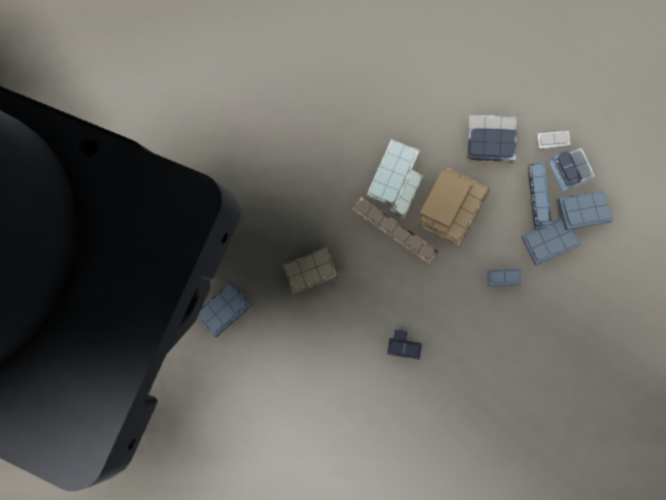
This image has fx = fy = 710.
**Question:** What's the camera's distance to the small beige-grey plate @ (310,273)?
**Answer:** 35.1 centimetres

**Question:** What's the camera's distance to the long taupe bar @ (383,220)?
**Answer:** 35.0 centimetres

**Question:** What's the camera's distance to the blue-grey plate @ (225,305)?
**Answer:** 35.5 centimetres

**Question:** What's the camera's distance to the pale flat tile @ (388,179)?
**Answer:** 35.3 centimetres

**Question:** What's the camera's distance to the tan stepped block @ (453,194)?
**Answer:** 33.9 centimetres

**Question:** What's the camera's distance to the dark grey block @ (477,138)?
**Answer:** 34.6 centimetres

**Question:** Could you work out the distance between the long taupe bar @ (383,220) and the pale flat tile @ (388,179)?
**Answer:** 2.1 centimetres

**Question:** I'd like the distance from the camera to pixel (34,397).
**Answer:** 14.1 centimetres

